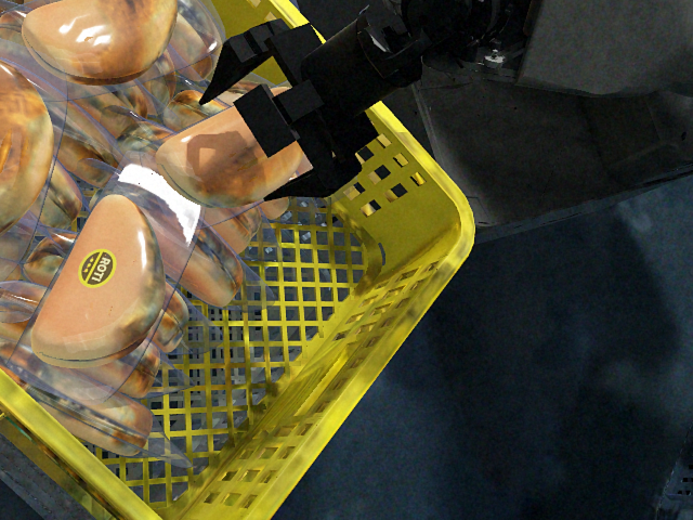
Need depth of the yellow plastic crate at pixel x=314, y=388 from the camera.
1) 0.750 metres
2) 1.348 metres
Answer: 1
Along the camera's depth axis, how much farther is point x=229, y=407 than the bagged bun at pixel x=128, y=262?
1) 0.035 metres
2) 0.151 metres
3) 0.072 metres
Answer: 2
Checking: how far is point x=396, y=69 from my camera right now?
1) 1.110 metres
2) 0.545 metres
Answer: 2
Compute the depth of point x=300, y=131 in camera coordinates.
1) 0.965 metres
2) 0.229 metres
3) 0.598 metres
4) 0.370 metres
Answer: 3
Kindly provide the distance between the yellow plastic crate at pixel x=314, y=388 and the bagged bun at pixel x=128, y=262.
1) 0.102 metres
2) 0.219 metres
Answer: 2
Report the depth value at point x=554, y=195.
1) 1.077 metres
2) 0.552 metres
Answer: 1
